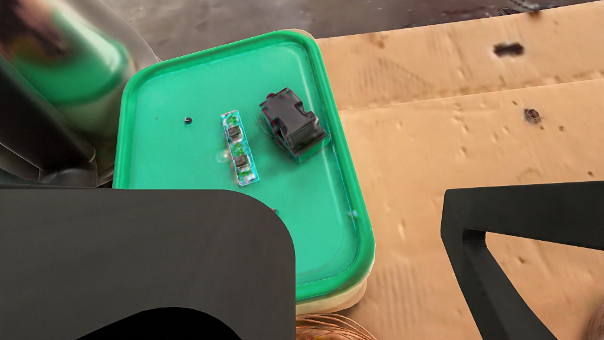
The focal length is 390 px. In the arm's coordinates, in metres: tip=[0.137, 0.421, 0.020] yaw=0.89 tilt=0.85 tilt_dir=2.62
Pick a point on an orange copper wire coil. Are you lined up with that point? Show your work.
Orange copper wire coil: pixel (313, 334)
Going straight down, the gripper lands at: (324, 284)
Gap right in the picture ~ -0.013 m
Gap up in the picture ~ -0.014 m
Picture right, in the arm's axes = (cos(yaw), sin(yaw)) = (cos(0.89), sin(0.89)) = (0.629, 0.777)
Picture up, in the arm's axes = (-sin(yaw), cos(yaw)) = (-0.777, 0.629)
Move = gap right * picture right + gap up * picture up = -0.013 * (0.629, 0.777) + (-0.014) * (-0.777, 0.629) = (0.003, -0.019) m
Goal = tip + move = (0.137, 0.421) + (0.003, -0.019) = (0.140, 0.402) m
Distance to move = sqrt(0.003**2 + (-0.019)**2) = 0.019 m
Lined up (within 0.02 m)? 0.019 < 0.02, so yes
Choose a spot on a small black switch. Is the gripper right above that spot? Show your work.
Small black switch: pixel (279, 108)
Going straight down, the gripper lands at: (324, 284)
Gap right in the picture ~ -0.021 m
Gap up in the picture ~ 0.099 m
Picture right, in the arm's axes = (cos(yaw), sin(yaw)) = (cos(0.89), sin(0.89)) = (0.629, 0.777)
Picture up, in the arm's axes = (-sin(yaw), cos(yaw)) = (-0.777, 0.629)
Move = gap right * picture right + gap up * picture up = -0.021 * (0.629, 0.777) + 0.099 * (-0.777, 0.629) = (-0.090, 0.046) m
Goal = tip + move = (0.137, 0.421) + (-0.090, 0.046) = (0.047, 0.467) m
Distance to move = sqrt((-0.090)**2 + 0.046**2) = 0.101 m
Lined up (within 0.02 m)? 0.101 >= 0.02, so no
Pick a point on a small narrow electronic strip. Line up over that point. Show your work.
Small narrow electronic strip: pixel (241, 168)
Going straight down, the gripper lands at: (324, 284)
Gap right in the picture ~ -0.046 m
Gap up in the picture ~ 0.070 m
Picture right, in the arm's axes = (cos(yaw), sin(yaw)) = (cos(0.89), sin(0.89)) = (0.629, 0.777)
Picture up, in the arm's axes = (-sin(yaw), cos(yaw)) = (-0.777, 0.629)
Move = gap right * picture right + gap up * picture up = -0.046 * (0.629, 0.777) + 0.070 * (-0.777, 0.629) = (-0.083, 0.008) m
Goal = tip + move = (0.137, 0.421) + (-0.083, 0.008) = (0.054, 0.429) m
Distance to move = sqrt((-0.083)**2 + 0.008**2) = 0.083 m
Lined up before the move (within 0.02 m)? 0.083 >= 0.02, so no
